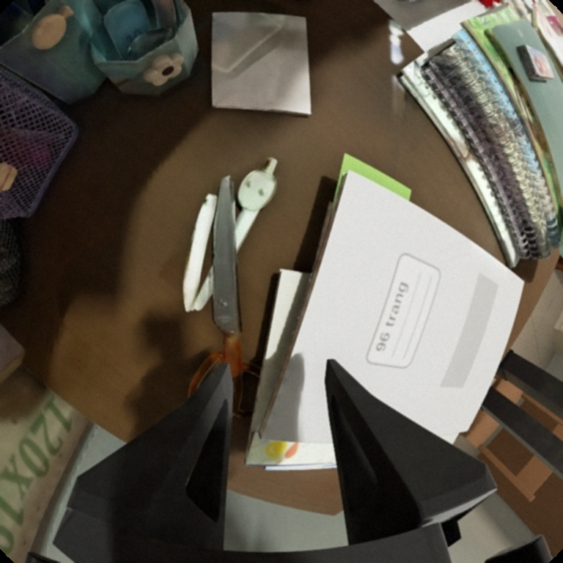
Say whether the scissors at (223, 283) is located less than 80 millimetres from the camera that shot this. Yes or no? No.
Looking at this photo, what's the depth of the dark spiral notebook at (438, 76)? Approx. 127 millimetres.
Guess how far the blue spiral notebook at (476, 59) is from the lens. Approx. 104 millimetres.
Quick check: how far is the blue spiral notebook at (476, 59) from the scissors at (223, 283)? Approx. 234 millimetres.
